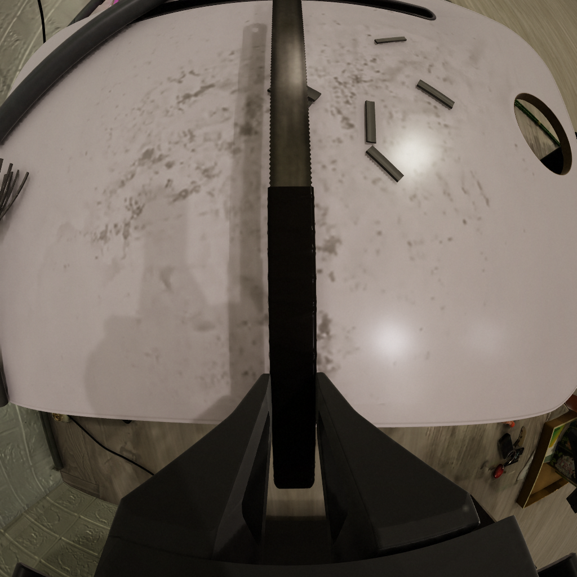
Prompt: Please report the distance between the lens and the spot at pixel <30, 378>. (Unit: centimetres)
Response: approx. 15.3 cm

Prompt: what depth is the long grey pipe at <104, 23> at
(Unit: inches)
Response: approx. 5.1 in

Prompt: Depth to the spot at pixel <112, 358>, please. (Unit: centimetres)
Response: approx. 15.3 cm

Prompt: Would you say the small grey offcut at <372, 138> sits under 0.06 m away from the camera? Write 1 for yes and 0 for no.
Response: 0

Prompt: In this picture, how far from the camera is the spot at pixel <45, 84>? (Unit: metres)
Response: approx. 0.139 m

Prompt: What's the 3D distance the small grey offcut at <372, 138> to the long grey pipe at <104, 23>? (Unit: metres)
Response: approx. 0.247 m

